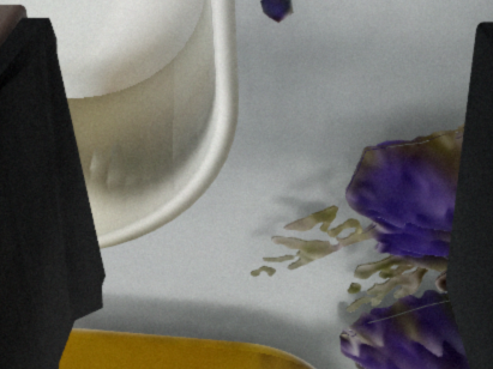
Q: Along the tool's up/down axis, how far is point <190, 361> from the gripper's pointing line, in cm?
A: down by 18.8
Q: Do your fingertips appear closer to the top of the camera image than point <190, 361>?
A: yes
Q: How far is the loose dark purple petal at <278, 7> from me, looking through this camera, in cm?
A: 21.5
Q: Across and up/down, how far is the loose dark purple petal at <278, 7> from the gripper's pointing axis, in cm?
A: right by 0.3, down by 4.3
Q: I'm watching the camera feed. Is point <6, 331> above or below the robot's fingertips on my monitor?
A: below
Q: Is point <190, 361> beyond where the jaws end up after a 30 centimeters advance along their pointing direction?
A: no
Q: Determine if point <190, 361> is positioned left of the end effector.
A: yes
